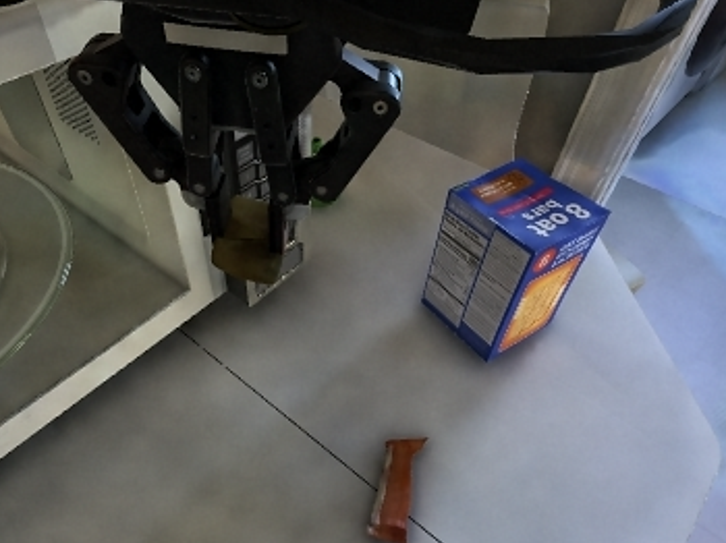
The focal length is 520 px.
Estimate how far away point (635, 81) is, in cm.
93.5
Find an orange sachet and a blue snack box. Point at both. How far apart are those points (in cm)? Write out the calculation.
Orange sachet: pixel (380, 523), depth ~ 38.2 cm
Blue snack box: pixel (521, 237), depth ~ 39.6 cm
Difference in the image plane ~ 23.8 cm
Depth difference = 39.6 - 38.2 = 1.4 cm
Distance = sqrt(difference in the image plane**2 + depth difference**2) = sqrt(23.8**2 + 1.4**2) = 23.8 cm
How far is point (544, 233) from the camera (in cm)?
40.1
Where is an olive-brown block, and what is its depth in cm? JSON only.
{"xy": [235, 260], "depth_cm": 26.8}
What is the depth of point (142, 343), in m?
0.452
